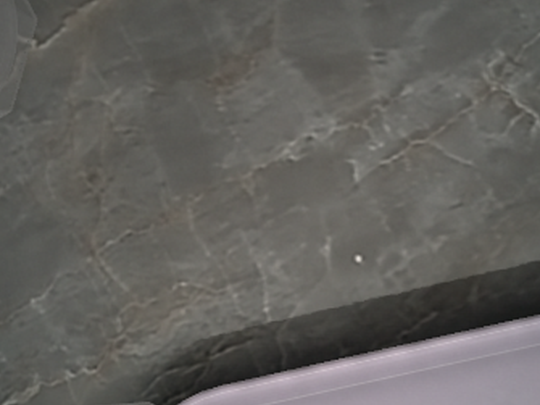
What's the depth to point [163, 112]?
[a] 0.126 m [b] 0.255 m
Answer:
b
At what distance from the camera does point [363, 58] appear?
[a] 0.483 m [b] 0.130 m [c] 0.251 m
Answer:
c
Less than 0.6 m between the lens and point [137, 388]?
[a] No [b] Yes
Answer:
b
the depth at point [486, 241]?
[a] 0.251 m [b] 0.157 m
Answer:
a
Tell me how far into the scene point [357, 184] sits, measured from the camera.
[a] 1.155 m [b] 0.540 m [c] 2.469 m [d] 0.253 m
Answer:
d
